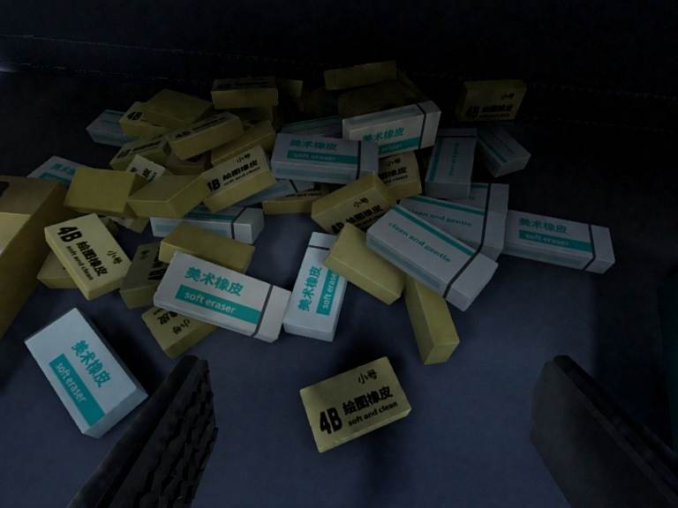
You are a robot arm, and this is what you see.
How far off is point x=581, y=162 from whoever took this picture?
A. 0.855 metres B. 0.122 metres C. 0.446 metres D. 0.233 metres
D
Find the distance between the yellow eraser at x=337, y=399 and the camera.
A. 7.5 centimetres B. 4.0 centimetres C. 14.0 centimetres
C
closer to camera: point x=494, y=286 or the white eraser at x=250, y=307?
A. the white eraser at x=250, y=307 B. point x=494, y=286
A
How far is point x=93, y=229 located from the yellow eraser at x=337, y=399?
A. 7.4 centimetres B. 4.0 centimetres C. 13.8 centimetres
C
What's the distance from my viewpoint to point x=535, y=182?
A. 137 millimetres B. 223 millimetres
B
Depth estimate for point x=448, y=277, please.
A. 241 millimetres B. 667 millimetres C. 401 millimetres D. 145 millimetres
D
